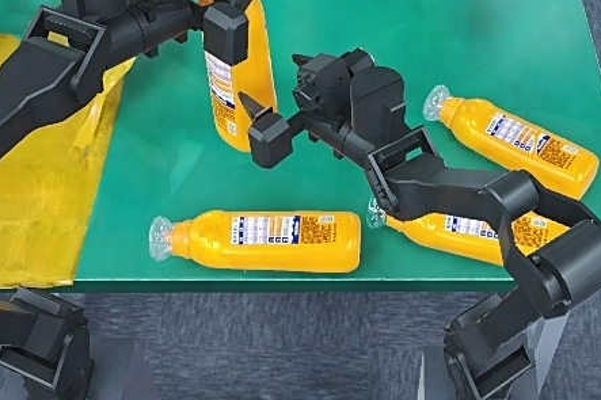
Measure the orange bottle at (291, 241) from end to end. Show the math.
True span ≈ 27.1 cm
Opposite edges: (171, 240), (359, 242)
Span in pixels = √((359 − 171)² + (242 − 240)²) = 188 px
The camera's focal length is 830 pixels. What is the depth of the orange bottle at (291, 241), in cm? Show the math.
Depth = focal length × true span / span in pixels = 830 × 27.1 / 188 = 119.6 cm
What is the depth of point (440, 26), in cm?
161.0
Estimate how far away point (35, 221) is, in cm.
126.2
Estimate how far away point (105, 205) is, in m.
1.290
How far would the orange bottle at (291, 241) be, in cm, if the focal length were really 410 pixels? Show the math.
Depth = focal length × true span / span in pixels = 410 × 27.1 / 188 = 59.1 cm
